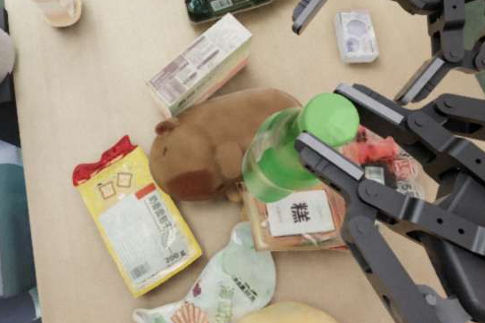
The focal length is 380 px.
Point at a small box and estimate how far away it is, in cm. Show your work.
Position in the image: (361, 32)
Edge pixels: (351, 10), (361, 62)
Apparent span = √((361 - 351)² + (62 - 10)²) = 53 px
Physical span ≈ 8.3 cm
Depth = focal length × physical span / apparent span = 380 × 8.3 / 53 = 59.5 cm
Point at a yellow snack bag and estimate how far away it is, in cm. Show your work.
Position in the image: (157, 249)
Edge pixels: (100, 160), (169, 276)
Apparent span = √((169 - 100)² + (276 - 160)²) = 135 px
Physical span ≈ 17.8 cm
Depth = focal length × physical span / apparent span = 380 × 17.8 / 135 = 50.1 cm
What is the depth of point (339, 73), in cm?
58.3
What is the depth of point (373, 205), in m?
0.183
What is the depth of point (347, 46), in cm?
57.1
